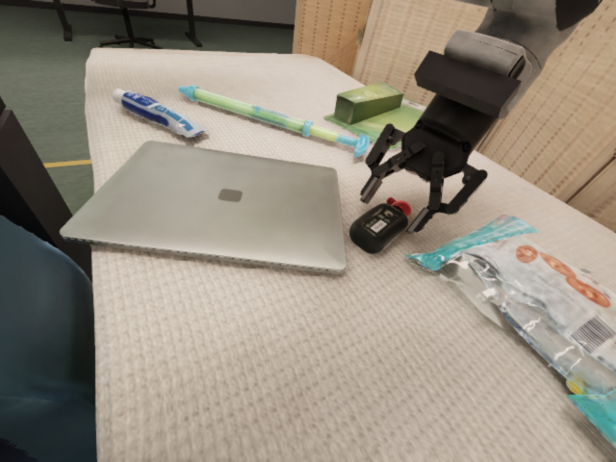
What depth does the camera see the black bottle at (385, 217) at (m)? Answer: ~0.356 m
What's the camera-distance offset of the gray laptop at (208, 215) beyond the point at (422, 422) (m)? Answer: ~0.103 m
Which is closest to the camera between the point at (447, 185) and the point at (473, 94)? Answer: the point at (473, 94)
